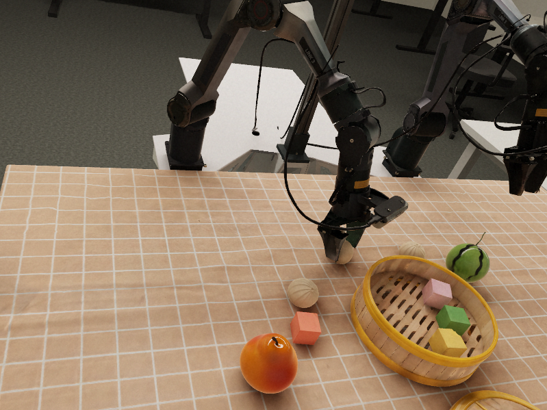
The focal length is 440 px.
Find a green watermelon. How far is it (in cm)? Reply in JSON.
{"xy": [459, 261], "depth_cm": 84.1}
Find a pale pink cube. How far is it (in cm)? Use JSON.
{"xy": [441, 296], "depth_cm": 74.9}
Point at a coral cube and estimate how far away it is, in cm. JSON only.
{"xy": [302, 335], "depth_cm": 67.4}
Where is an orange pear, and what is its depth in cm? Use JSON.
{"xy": [264, 365], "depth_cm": 57.3}
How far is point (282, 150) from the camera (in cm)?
116.2
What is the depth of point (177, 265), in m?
0.77
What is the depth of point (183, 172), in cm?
98.3
